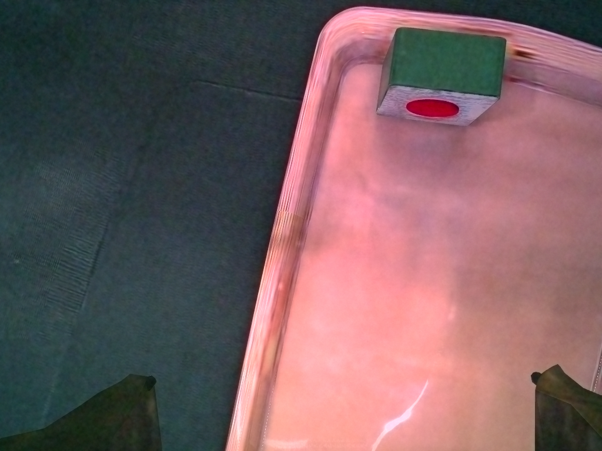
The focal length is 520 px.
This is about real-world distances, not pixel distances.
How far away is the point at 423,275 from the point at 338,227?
0.039 meters

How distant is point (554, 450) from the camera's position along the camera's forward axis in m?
0.076

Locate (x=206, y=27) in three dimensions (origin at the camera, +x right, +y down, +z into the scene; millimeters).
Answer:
(-39, -82, 215)

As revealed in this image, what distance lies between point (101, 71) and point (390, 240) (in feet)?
0.453

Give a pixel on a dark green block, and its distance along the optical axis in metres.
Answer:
(439,72), 0.172 metres

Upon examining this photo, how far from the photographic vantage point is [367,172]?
20.9 centimetres

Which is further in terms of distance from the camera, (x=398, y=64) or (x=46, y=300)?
(x=46, y=300)

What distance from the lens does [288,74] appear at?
0.213 meters

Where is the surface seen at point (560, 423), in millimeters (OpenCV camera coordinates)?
(37, 28, 74)

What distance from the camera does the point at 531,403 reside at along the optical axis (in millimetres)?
205

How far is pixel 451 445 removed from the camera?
8.09 inches

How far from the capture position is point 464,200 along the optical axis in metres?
0.208

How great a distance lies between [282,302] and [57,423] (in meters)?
0.135

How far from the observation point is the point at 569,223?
0.681ft

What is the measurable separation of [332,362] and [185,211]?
0.086 metres

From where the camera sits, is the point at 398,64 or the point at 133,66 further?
the point at 133,66

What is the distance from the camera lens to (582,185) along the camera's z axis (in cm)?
20.8

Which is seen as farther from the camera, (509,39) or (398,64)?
(509,39)
